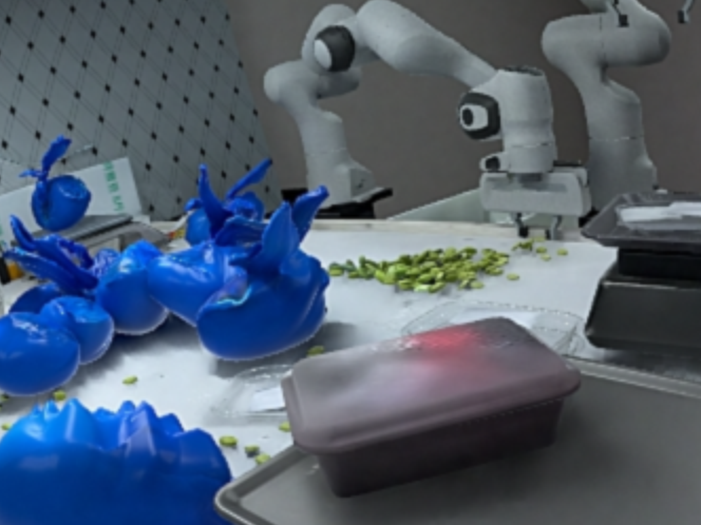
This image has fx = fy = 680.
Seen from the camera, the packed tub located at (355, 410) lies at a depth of 1 ft.
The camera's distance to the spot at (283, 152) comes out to 9 ft.
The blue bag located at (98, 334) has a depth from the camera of 3 ft.
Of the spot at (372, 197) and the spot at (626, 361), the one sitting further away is the spot at (372, 197).
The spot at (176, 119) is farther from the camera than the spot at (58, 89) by 1 ft.
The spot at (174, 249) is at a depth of 5 ft.
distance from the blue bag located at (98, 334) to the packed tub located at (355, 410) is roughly 2 ft
